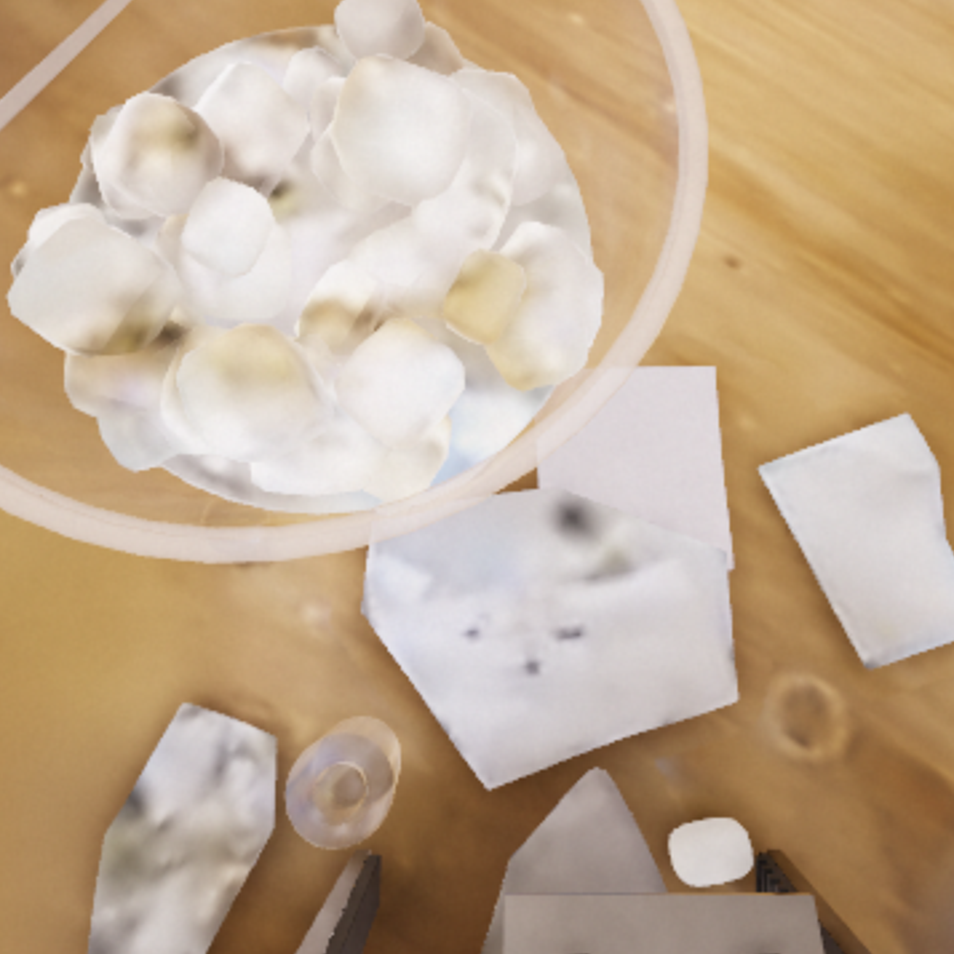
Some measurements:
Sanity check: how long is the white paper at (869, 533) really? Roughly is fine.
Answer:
6 cm
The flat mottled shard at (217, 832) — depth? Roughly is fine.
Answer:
16 cm
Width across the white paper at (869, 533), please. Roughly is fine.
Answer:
4 cm
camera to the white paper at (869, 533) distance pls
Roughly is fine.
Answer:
18 cm
